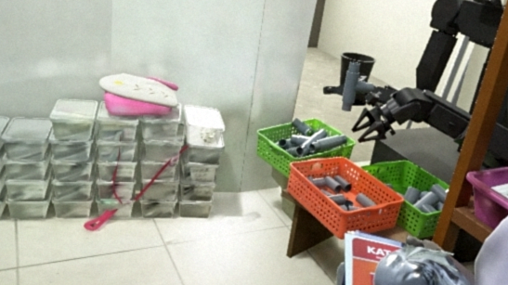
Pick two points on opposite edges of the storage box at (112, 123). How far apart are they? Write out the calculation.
Physical size ~ 11.5 cm
Opposite edges: (96, 119), (135, 130)
Apparent size = sqrt((135 - 96)**2 + (130 - 119)**2) = 41 px
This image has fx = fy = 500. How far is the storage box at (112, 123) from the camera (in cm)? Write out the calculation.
Depth = focal length * physical size / apparent size = 500 * 11.5 / 41 = 140.2 cm
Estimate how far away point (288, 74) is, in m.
1.79
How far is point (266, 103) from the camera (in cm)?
179.2
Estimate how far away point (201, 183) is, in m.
1.66
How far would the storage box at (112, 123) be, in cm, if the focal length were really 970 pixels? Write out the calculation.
Depth = focal length * physical size / apparent size = 970 * 11.5 / 41 = 272.1 cm
